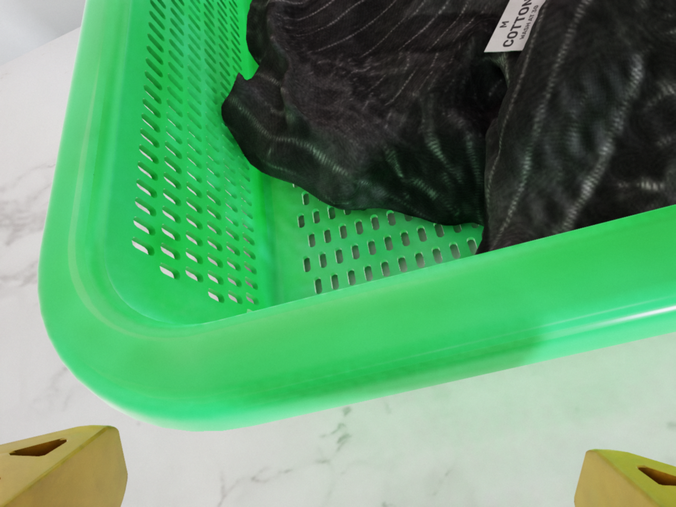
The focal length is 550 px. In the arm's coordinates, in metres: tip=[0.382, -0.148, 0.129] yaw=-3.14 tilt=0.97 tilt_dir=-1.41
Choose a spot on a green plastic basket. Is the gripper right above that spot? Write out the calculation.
Green plastic basket: at (109, 288)
Where the gripper would land: below the image
Gap right in the image ≈ -0.067 m
Gap up in the image ≈ 0.044 m
Image right, in the arm's axes = (cos(yaw), sin(yaw)) = (cos(-3.14), sin(-3.14)) = (-1.000, -0.002)
Image up, in the arm's axes = (-sin(yaw), cos(yaw)) = (0.002, -1.000)
Move = gap right · image right + gap up · image up = -0.067 · (-1.000, -0.002) + 0.044 · (0.002, -1.000) = (0.067, -0.044) m
Goal = tip + move = (0.382, -0.148) + (0.067, -0.044) = (0.449, -0.192) m
Distance to move = √(0.067² + (-0.044)²) = 0.080 m
Lined up (within 0.02 m)? 0.080 ≥ 0.02, so no
